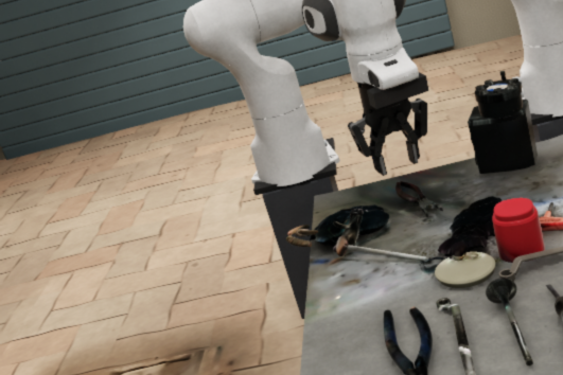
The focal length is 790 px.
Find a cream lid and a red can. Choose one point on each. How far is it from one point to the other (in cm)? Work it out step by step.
Cream lid: at (472, 262), depth ≈ 110.5 cm
Red can: at (526, 227), depth ≈ 106.6 cm
Offset across the image ≈ 8.4 cm
Depth offset = 110.5 - 106.6 = 3.9 cm
Distance = sqrt(offset across the image^2 + depth offset^2) = sqrt(8.4^2 + 3.9^2) = 9.3 cm
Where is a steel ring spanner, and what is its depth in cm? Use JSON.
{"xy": [469, 371], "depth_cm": 88.9}
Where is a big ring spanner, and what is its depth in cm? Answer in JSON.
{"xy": [508, 272], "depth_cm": 106.2}
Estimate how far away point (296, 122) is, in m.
1.554
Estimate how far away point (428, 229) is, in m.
1.252
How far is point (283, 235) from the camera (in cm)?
161.5
